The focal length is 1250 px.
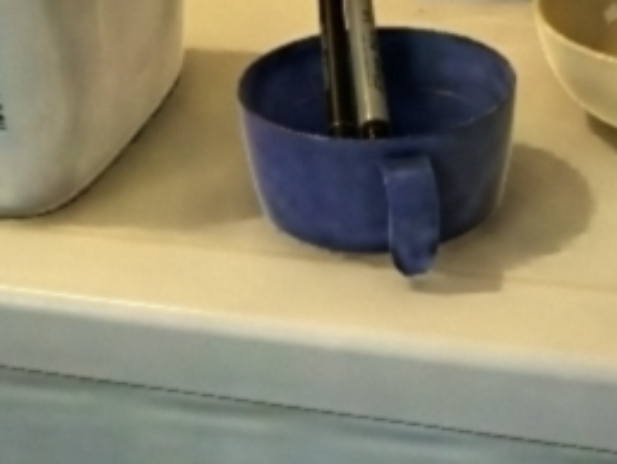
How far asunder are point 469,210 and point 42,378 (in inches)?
6.60

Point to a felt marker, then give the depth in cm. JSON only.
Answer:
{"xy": [361, 54], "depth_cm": 49.4}

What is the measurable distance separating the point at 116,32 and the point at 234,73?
0.11 metres

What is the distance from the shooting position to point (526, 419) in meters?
0.41

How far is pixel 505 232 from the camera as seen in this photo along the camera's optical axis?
46.6 centimetres

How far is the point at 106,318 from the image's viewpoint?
44.1 cm

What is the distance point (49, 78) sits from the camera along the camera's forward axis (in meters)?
0.47

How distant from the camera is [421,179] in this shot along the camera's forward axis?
41.9 cm

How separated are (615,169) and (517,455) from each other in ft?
0.46

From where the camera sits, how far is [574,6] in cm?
56.1

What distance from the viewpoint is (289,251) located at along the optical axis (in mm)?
465

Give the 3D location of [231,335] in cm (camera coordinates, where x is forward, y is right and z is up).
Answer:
(42.7, -2.6, -3.5)

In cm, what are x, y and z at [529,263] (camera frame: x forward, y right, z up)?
(44.6, 7.9, -1.1)

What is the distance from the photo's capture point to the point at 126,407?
1.509 feet
